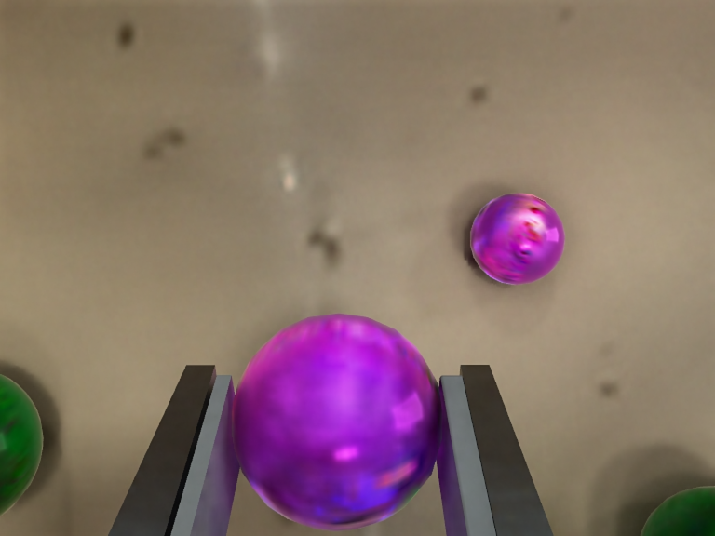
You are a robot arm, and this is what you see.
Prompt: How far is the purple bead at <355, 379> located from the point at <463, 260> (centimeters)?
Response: About 15.1 cm.

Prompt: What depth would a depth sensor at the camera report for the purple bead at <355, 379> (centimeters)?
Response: About 8.2 cm.

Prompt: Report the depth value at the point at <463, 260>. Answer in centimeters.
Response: About 22.7 cm.

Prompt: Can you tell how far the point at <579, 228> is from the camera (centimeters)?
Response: About 22.9 cm.

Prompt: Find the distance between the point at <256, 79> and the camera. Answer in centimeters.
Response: About 22.4 cm.

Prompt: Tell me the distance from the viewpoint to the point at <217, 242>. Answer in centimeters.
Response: About 22.3 cm.

